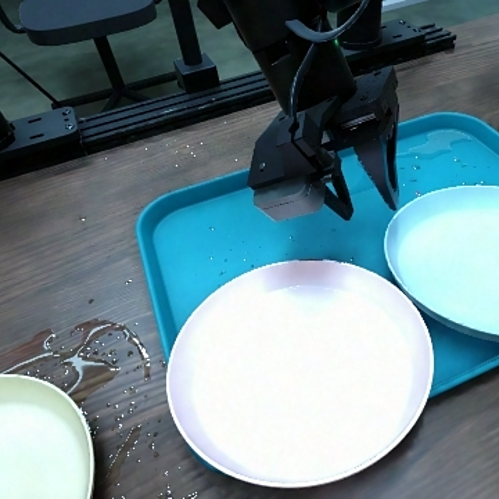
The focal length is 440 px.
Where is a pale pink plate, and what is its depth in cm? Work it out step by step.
Pixel: (355, 361)
Edge pixels: (166, 373), (433, 373)
Apparent size = 433 - 166 = 267 px
True size ≈ 18.3 cm
Distance = focal length × true size / apparent size = 440 × 18.3 / 267 = 30.2 cm
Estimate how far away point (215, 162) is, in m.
0.521
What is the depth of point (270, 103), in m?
0.608
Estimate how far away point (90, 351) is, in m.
0.356
